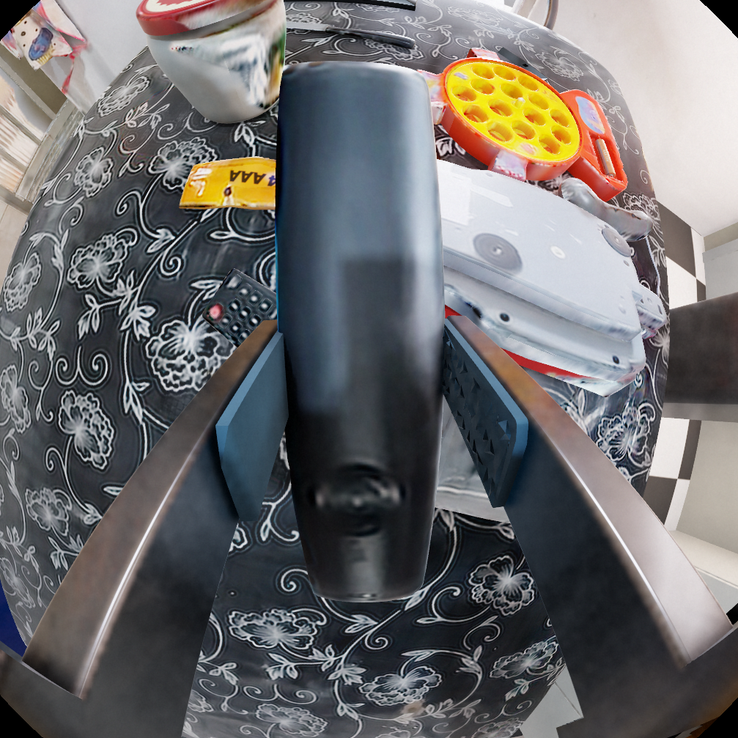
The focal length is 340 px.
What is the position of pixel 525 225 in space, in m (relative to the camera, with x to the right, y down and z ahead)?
(0.093, -0.085, 0.175)

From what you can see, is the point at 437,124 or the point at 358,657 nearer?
the point at 358,657

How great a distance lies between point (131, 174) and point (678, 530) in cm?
210.5

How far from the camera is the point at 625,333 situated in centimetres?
15.1

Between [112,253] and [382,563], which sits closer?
[382,563]

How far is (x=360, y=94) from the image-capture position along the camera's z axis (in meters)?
0.065

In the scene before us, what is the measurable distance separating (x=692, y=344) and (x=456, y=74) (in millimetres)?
417

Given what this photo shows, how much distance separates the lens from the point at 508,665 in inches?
8.58

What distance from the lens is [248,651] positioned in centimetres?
20.5

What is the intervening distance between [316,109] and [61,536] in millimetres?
377

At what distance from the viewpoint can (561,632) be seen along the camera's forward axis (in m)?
0.029

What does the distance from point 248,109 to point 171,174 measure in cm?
8.5

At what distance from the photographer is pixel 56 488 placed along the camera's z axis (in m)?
0.202

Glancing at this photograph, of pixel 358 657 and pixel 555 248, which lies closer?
pixel 555 248

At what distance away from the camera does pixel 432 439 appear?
88 mm

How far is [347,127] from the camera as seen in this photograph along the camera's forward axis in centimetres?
6.7

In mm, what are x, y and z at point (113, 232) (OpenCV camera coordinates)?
(-219, -117, 218)

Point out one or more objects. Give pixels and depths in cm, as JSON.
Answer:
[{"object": "knife", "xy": [395, 39], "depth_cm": 23.4}, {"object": "orange battery packet", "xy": [225, 191], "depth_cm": 21.9}]
